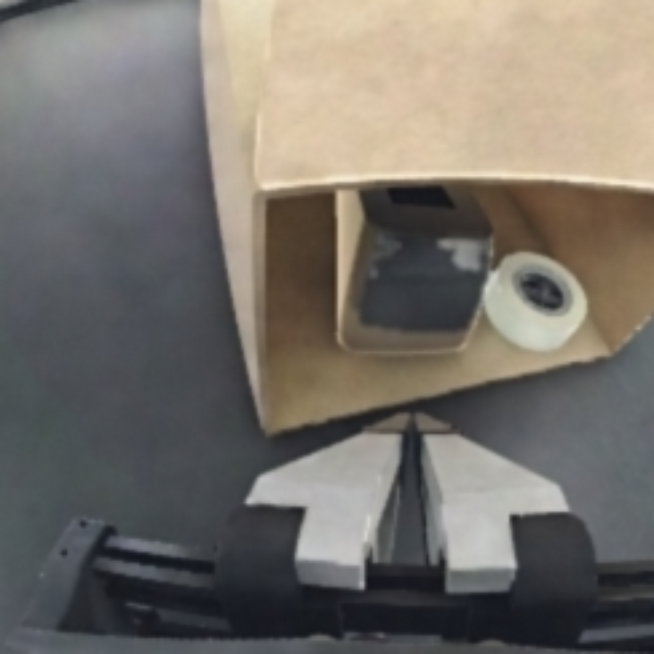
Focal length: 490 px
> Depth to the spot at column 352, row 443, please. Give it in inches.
About 4.8 in from the camera.
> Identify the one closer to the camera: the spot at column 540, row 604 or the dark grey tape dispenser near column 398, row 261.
The spot at column 540, row 604 is closer.
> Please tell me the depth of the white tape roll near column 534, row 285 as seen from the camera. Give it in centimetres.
The white tape roll near column 534, row 285 sits about 23.6 cm away.
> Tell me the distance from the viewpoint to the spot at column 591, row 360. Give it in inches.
9.0 in or so.
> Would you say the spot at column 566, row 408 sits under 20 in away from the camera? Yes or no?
yes
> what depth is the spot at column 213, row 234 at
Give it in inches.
Approximately 10.1 in.
